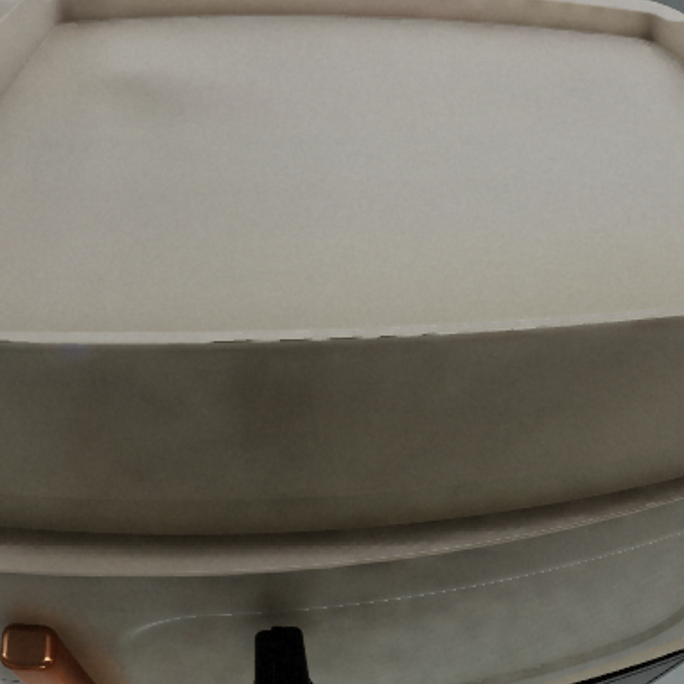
Input: i need the depth for the cream container at (462,315)
Use centimetres.
Output: approx. 13.0 centimetres
Input: Estimate the distance from the camera to point (564,532). Use centimetres.
Output: approx. 12.5 centimetres
Input: Range to point (349,465)? Use centimetres.
Output: approx. 10.4 centimetres
Input: Can you estimate how far the cream container at (462,315) is from point (218,444)? Use centimetres.
Output: approx. 5.8 centimetres
Input: Of point (218,444) and point (284,230), which has the smaller depth?
Output: point (218,444)
Input: Tell me the distance between the camera and point (105,96). Use centimetres.
Output: approx. 19.0 centimetres
